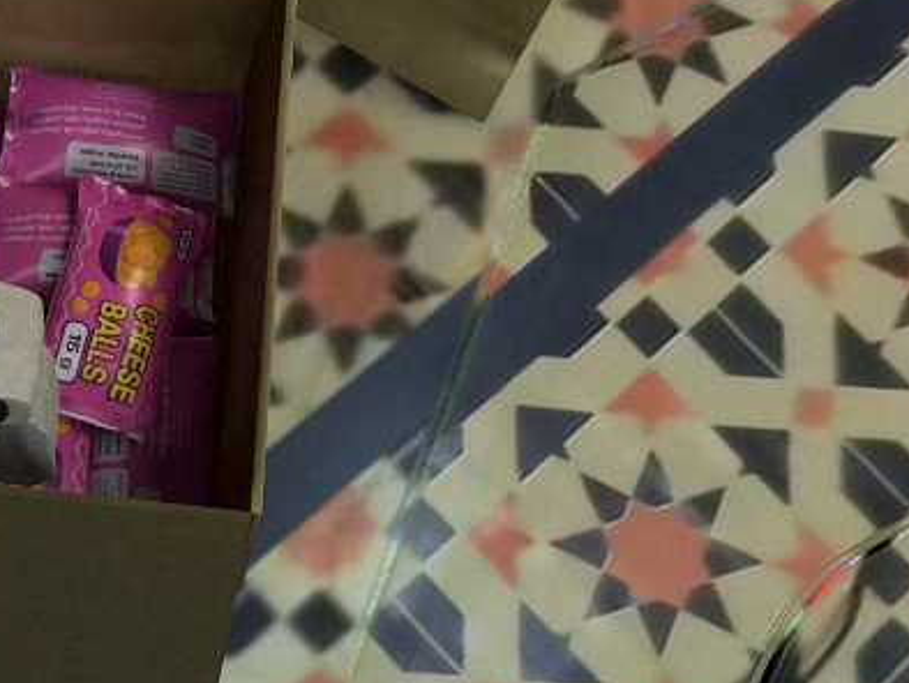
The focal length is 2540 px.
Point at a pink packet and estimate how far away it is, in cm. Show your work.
Location: (114, 328)
Opposite edges: (81, 419), (145, 196)
Apparent size = sqrt((145 - 81)**2 + (419 - 196)**2) = 232 px
Actual size ~ 12.9 cm
Distance from the camera = focal length * actual size / apparent size = 2540 * 12.9 / 232 = 141.2 cm
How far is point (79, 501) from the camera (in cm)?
115.6
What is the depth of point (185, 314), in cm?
138.5
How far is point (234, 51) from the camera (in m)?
1.390
